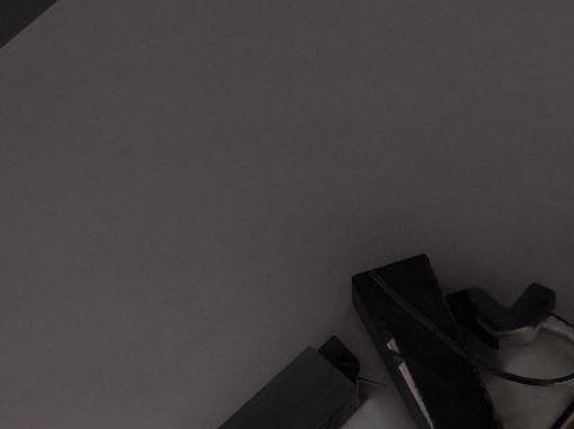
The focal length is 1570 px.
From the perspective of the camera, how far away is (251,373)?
146.6 cm

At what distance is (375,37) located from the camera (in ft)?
5.593

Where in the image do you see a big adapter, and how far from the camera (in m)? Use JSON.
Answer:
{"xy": [457, 395], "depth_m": 1.390}

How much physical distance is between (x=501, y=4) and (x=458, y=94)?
13.8 cm

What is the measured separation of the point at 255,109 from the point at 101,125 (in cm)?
16.3

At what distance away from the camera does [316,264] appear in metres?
1.534

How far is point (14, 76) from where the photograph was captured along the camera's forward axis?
1700mm

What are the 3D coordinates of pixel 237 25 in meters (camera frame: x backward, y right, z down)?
(-1.727, -0.054, -0.209)

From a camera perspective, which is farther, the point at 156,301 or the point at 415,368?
the point at 156,301

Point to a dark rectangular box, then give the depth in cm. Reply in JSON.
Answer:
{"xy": [322, 395], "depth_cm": 141.4}

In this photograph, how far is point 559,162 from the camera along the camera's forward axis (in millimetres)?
1591

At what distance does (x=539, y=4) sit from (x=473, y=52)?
0.331ft

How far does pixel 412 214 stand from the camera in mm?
1564

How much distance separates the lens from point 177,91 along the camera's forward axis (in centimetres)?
167.5

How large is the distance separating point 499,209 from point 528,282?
9.1 centimetres

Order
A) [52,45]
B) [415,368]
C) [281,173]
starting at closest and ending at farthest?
[415,368], [281,173], [52,45]

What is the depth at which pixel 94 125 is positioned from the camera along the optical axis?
165.4 centimetres

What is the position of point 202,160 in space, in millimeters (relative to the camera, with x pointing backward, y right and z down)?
(-1619, -87, -56)

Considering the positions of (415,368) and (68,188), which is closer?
(415,368)
